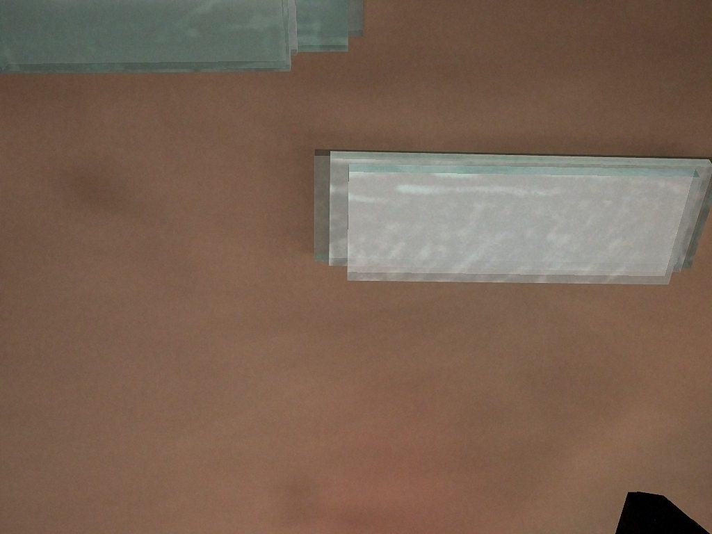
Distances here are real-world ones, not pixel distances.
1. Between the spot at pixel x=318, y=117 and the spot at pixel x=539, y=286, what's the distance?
6.7 cm
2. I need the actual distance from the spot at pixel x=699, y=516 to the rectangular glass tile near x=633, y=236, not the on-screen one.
11.8 cm
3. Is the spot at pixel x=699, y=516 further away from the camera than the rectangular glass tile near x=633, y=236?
yes
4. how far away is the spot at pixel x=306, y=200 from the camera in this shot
18.7 cm
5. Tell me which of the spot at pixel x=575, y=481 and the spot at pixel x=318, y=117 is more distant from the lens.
the spot at pixel x=575, y=481
